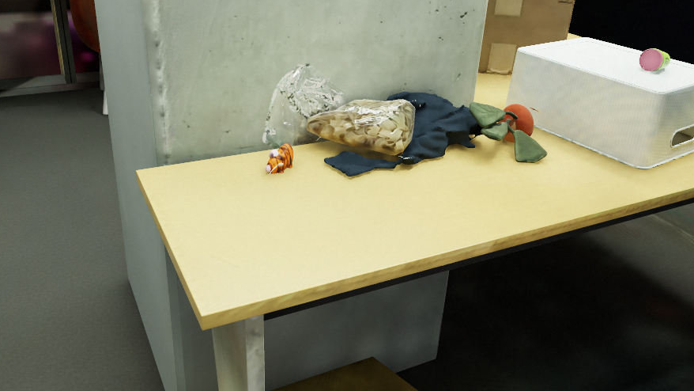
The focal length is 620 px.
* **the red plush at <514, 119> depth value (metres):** 1.31
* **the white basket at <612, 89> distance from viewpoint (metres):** 1.25
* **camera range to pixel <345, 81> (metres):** 1.27
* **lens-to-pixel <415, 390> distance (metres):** 1.59
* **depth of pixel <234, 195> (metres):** 1.07
